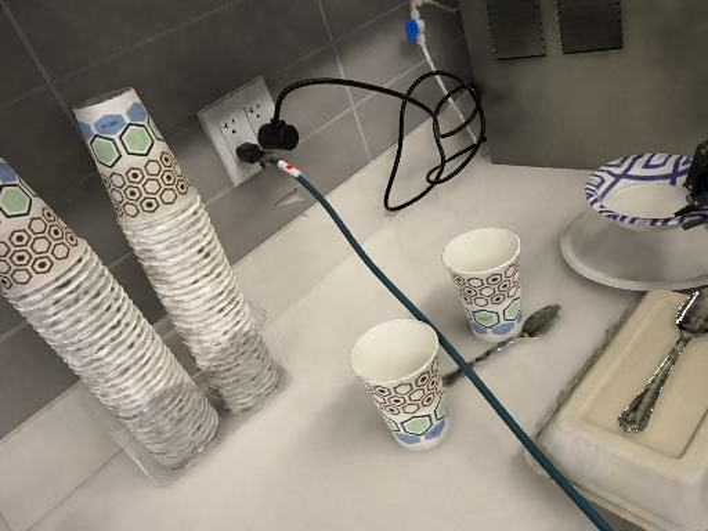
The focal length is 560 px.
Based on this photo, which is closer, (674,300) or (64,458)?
(674,300)

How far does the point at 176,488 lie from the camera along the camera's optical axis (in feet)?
2.10

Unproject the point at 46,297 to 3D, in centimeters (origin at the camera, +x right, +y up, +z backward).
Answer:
(-28.8, -3.0, -52.6)

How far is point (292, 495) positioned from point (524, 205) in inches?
22.62

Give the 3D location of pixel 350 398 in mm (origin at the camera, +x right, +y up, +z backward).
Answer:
(-4, -159, -671)

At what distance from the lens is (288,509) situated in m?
0.57

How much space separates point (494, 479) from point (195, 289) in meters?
0.36

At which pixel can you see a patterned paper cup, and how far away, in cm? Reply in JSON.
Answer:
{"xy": [393, 374], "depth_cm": 60.4}

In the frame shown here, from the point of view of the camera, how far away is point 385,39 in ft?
3.08

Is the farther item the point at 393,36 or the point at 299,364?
the point at 393,36

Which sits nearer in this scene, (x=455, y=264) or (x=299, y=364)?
(x=455, y=264)

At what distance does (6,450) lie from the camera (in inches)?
24.83

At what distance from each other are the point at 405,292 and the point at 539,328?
8.28 inches

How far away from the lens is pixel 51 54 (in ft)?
1.99

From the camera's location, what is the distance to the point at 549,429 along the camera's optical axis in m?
0.48

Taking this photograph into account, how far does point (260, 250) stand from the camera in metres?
0.82

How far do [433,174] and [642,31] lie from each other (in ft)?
1.37

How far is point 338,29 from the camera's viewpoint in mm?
868

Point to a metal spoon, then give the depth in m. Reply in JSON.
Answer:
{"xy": [539, 320], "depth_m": 0.671}
